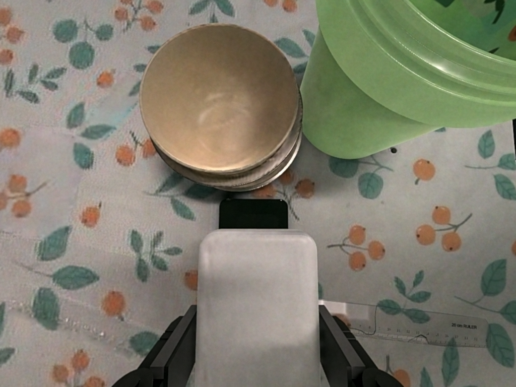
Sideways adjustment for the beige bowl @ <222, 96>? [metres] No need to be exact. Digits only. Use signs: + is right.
-0.04

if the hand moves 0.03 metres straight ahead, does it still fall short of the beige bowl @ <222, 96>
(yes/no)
yes

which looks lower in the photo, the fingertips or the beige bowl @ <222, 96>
the fingertips

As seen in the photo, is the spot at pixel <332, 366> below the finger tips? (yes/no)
yes

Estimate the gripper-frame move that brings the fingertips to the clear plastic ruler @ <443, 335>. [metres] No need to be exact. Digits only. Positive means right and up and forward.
+0.19, -0.07, +0.07

